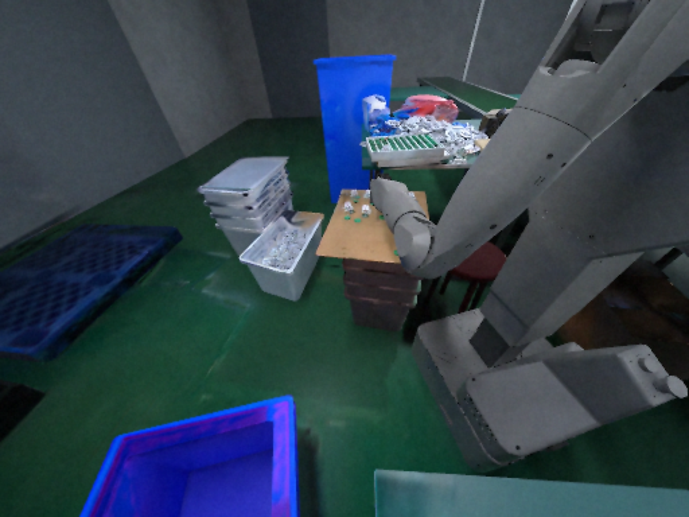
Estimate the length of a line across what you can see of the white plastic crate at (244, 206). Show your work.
True size ≈ 66.6 cm
Opposite edges: (215, 224), (289, 172)
Apparent size = sqrt((289 - 215)^2 + (224 - 172)^2) = 90 px
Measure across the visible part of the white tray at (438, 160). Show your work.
True size ≈ 35.8 cm
Opposite edges: (376, 162), (449, 157)
Apparent size = sqrt((449 - 376)^2 + (162 - 157)^2) = 73 px
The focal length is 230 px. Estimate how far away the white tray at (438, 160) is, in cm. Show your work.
Depth = focal length * true size / apparent size = 230 * 35.8 / 73 = 112.8 cm
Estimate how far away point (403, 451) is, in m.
0.92
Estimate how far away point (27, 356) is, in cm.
120.7
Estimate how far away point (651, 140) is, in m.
0.37
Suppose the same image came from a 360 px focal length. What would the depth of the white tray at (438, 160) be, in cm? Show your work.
Depth = focal length * true size / apparent size = 360 * 35.8 / 73 = 176.5 cm
